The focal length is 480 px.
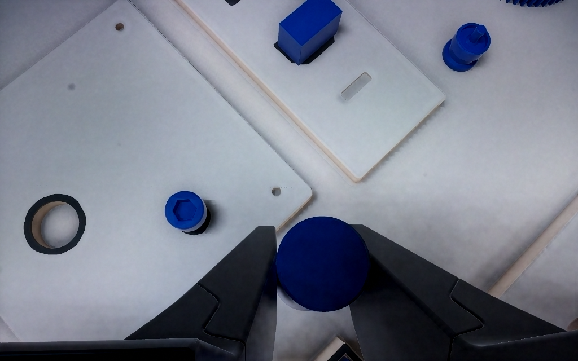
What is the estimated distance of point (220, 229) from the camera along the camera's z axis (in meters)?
0.173

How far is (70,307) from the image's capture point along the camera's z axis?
0.544 ft

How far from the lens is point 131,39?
0.187m

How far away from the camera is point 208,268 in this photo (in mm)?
170

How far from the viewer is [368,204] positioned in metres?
0.187

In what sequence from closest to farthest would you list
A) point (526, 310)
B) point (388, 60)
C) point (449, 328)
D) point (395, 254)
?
point (449, 328), point (395, 254), point (526, 310), point (388, 60)

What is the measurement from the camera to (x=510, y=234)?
0.187 meters

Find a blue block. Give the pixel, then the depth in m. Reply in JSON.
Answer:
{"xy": [311, 21], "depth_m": 0.174}

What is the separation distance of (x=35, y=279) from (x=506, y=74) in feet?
0.656

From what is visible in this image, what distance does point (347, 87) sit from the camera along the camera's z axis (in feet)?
0.614

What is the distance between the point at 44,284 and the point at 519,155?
18.7cm

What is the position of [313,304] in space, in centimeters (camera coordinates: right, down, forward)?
(0.4, 2.1, 7.9)

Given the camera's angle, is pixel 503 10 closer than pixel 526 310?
No

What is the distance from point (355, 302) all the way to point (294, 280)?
0.022 metres

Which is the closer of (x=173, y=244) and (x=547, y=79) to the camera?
(x=173, y=244)

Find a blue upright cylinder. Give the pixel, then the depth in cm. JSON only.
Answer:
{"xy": [333, 249], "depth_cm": 8.1}

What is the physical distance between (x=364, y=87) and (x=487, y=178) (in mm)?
62

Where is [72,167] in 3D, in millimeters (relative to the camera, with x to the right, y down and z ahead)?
(-80, -5, 176)

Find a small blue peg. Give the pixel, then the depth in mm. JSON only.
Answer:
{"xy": [185, 208], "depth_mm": 160}

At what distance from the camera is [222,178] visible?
6.98 inches
